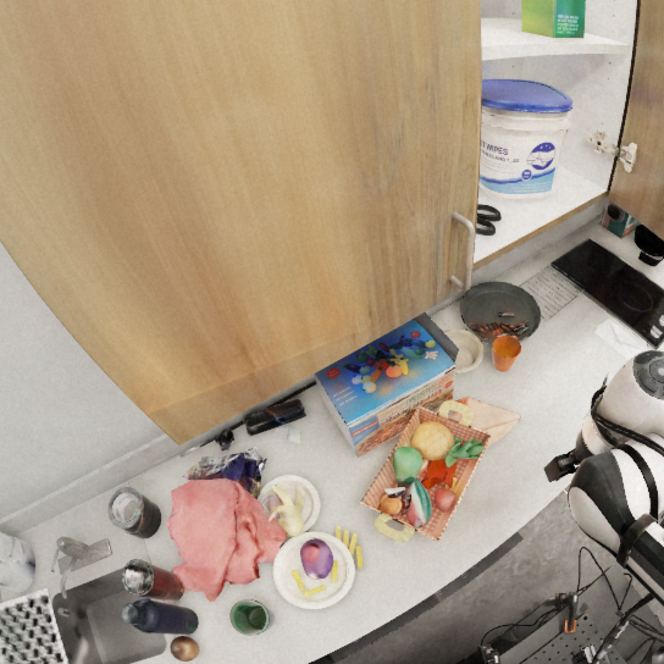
Query: which is deeper the coral red cloth at (227, 516) or the green carton at (541, 11)
(A) the green carton
(B) the coral red cloth
Result: B
Query: Please compute the straight-line distance between the dark gray round pan at (482, 308) and the green carton at (541, 11).
(A) 393 mm
(B) 592 mm
(C) 890 mm
(D) 1340 mm
Result: C
Query: dist the white plate at (292, 595) to point (360, 562)?
(A) 167 mm
(B) 80 mm
(C) 38 mm
Result: A
